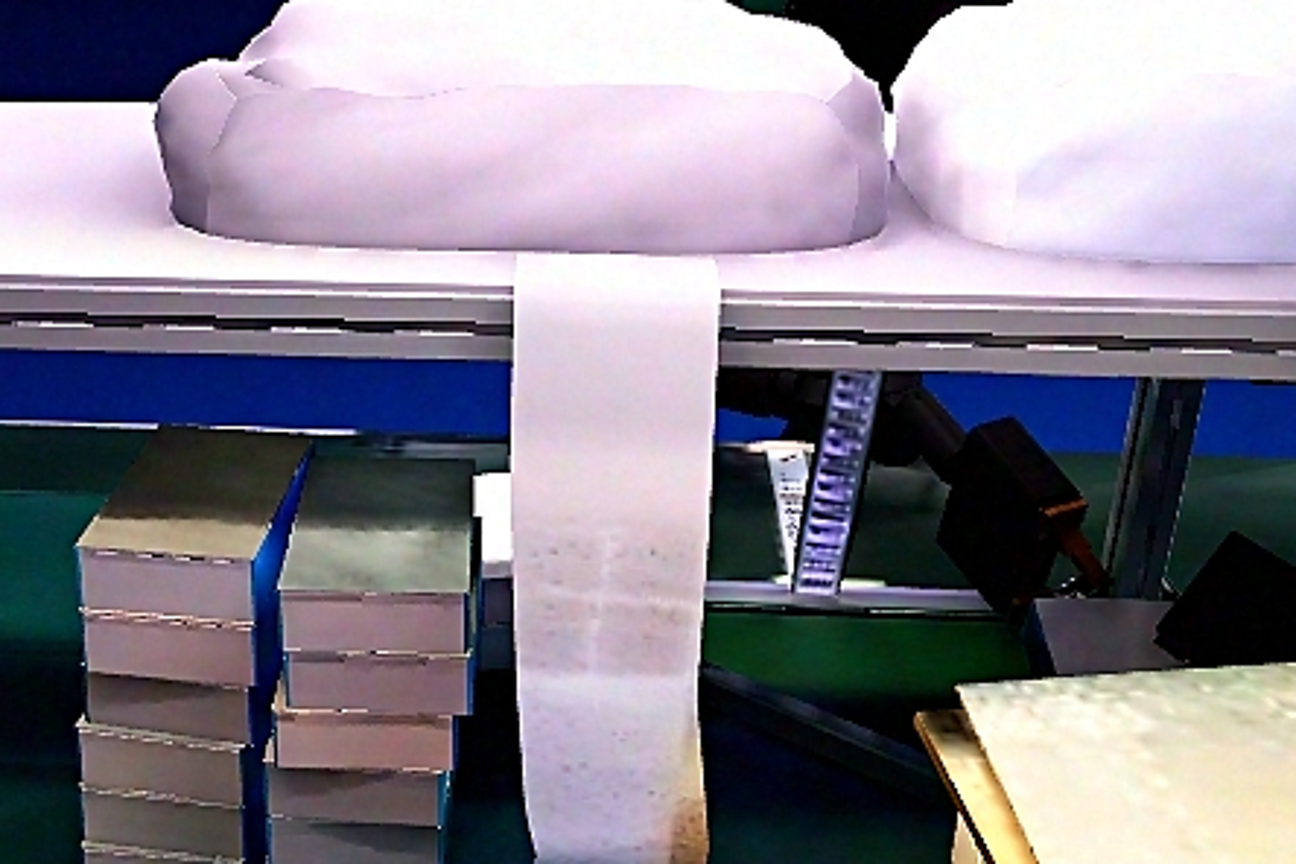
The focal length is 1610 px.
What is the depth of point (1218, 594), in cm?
111.8
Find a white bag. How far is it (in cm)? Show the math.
Location: (319, 103)
Edge pixels: (151, 121), (883, 121)
Apparent size = 883 - 151 = 732 px
Actual size ≈ 42.1 cm
Distance = focal length * actual size / apparent size = 1610 * 42.1 / 732 = 92.6 cm
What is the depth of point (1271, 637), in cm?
109.2
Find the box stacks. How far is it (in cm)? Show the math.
Location: (141, 789)
Edge pixels: (79, 807), (448, 825)
Apparent size = sqrt((448 - 79)^2 + (825 - 807)^2) = 369 px
Actual size ≈ 24.0 cm
Distance = focal length * actual size / apparent size = 1610 * 24.0 / 369 = 104.7 cm
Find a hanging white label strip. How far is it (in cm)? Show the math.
Location: (614, 798)
Edge pixels: (514, 616), (700, 621)
Apparent size = sqrt((700 - 514)^2 + (621 - 616)^2) = 186 px
Actual size ≈ 10.1 cm
Distance = focal length * actual size / apparent size = 1610 * 10.1 / 186 = 87.4 cm
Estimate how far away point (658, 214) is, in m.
0.892
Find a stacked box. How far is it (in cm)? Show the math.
Location: (366, 564)
Edge pixels: (286, 552), (472, 557)
Apparent size = sqrt((472 - 286)^2 + (557 - 552)^2) = 186 px
Actual size ≈ 11.1 cm
Distance = focal length * actual size / apparent size = 1610 * 11.1 / 186 = 96.1 cm
